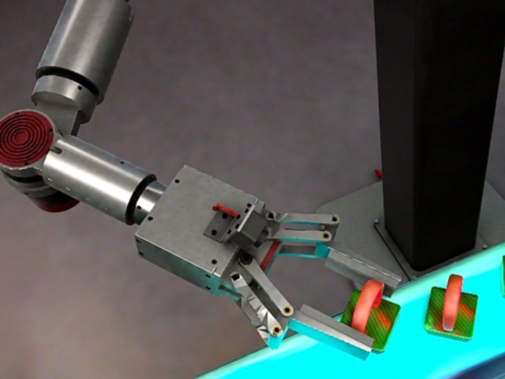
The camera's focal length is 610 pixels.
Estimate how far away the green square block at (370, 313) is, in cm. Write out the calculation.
Real size ≈ 4.2 cm
Endpoints: (347, 304), (395, 324)
Size in pixels = sqrt((395 - 347)^2 + (324 - 304)^2) = 52 px
Depth = focal length * real size / size in pixels = 610 * 4.2 / 52 = 49.3 cm
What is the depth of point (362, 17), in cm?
209.8
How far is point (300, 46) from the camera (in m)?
2.060
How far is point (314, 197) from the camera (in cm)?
163.4
